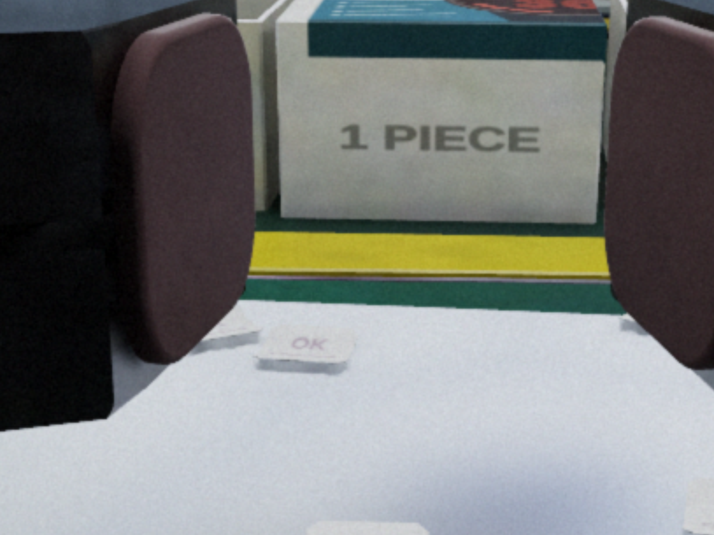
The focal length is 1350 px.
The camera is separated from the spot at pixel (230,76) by 5.2 inches.
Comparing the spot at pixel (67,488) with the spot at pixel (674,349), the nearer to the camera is the spot at pixel (674,349).
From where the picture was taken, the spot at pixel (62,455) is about 10.2 inches away.
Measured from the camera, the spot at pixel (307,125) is 16.5 inches away.
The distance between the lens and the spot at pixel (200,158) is 4.9 inches.
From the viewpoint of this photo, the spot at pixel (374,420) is 10.7 inches away.
